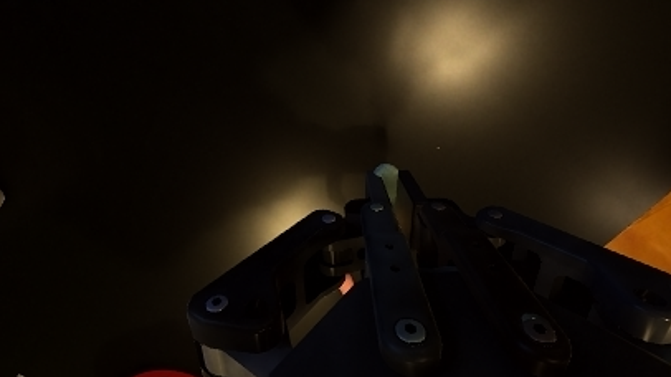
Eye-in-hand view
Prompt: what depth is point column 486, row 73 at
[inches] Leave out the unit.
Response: 7.8

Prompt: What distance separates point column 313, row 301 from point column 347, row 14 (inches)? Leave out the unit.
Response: 5.9

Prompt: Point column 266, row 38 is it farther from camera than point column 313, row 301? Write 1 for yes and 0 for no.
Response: 1

